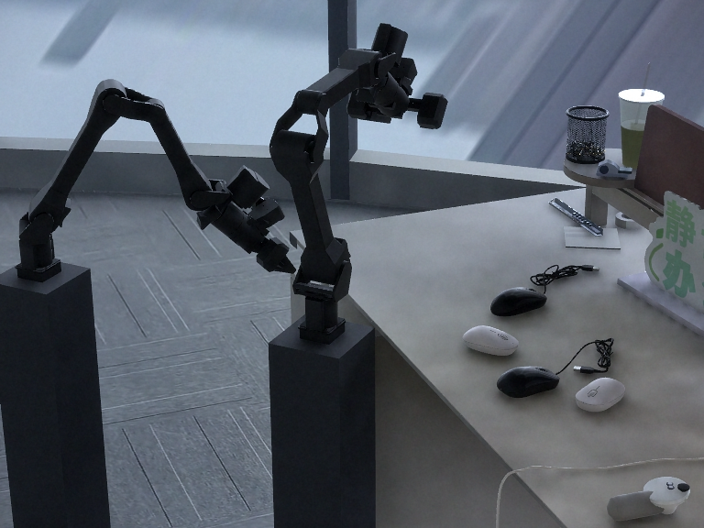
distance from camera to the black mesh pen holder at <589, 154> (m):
3.17
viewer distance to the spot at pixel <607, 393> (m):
2.54
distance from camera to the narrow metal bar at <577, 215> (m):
3.30
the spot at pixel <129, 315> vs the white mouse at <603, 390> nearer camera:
white mouse at <603, 390>
